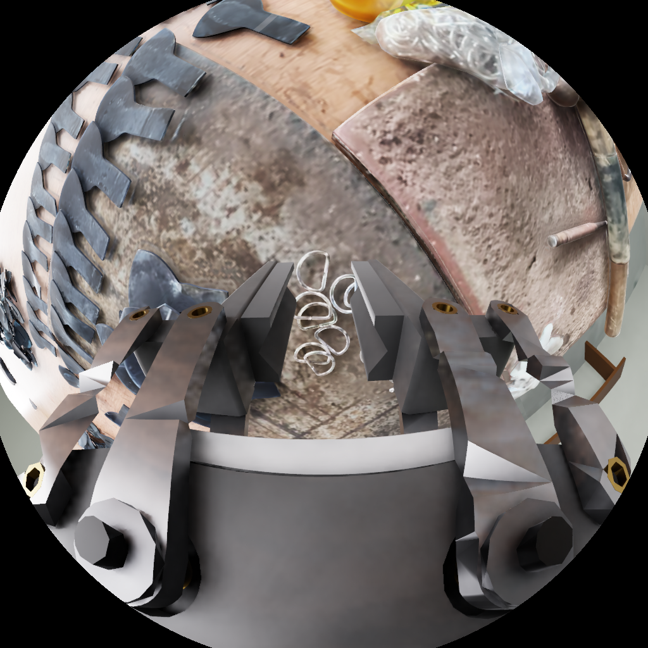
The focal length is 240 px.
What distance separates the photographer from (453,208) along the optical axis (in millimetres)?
109

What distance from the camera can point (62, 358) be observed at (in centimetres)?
17.9

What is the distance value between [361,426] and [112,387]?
0.299 m

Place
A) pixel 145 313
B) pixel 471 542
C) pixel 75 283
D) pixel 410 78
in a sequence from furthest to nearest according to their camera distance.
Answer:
pixel 75 283 > pixel 410 78 > pixel 145 313 > pixel 471 542

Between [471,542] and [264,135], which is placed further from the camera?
[264,135]

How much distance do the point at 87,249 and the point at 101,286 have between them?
0.110ft

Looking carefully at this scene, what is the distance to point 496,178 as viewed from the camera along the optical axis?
0.313 ft

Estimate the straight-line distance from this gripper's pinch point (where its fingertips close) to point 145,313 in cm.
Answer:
7.6

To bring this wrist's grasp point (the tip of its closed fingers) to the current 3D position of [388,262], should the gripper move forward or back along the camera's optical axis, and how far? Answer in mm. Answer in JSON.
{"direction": "forward", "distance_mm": 21}

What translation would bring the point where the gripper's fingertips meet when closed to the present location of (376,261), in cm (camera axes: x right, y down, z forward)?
(2.4, -1.0, -0.7)

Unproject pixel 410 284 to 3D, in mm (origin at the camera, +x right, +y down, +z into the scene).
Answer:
(52, -24, 135)

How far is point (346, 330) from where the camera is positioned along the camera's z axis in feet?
0.491

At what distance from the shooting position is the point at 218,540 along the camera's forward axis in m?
0.014

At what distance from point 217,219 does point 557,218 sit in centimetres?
23.3

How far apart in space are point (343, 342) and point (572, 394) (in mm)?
134

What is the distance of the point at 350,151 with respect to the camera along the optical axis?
0.099m

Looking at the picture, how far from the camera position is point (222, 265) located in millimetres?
127

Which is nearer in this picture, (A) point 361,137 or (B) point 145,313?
(B) point 145,313

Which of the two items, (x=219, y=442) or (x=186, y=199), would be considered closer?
(x=219, y=442)

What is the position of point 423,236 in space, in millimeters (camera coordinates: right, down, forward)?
(56, -49, 119)

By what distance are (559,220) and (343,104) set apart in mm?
173

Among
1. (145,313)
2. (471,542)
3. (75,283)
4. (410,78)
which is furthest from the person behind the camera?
(75,283)

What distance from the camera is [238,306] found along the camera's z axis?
0.198 ft

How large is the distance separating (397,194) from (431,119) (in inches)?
2.03

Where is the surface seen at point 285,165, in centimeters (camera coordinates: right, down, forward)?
(-2.0, -8.1, 10.1)

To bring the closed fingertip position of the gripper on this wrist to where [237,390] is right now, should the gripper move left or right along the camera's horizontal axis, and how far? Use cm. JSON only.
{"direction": "left", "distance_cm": 2.0}

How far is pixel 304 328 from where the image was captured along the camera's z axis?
14.5 cm
